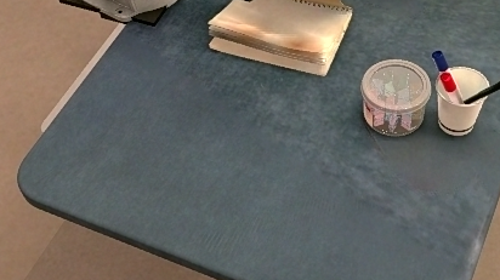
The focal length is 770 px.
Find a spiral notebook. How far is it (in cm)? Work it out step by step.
Location: (293, 23)
Endpoints: (224, 9), (343, 36)
Size in the image = sqrt((343 - 224)**2 + (36 - 9)**2) = 122 px
Real size ~ 20.9 cm
Distance from the camera = focal length * real size / size in the image = 770 * 20.9 / 122 = 131.9 cm
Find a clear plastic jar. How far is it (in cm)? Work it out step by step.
Location: (410, 83)
Endpoints: (360, 87), (430, 87)
Size in the image = 430 - 360 = 70 px
Real size ~ 9.9 cm
Distance from the camera = focal length * real size / size in the image = 770 * 9.9 / 70 = 108.9 cm
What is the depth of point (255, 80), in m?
1.235
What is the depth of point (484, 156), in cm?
109.4
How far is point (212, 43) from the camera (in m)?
1.288
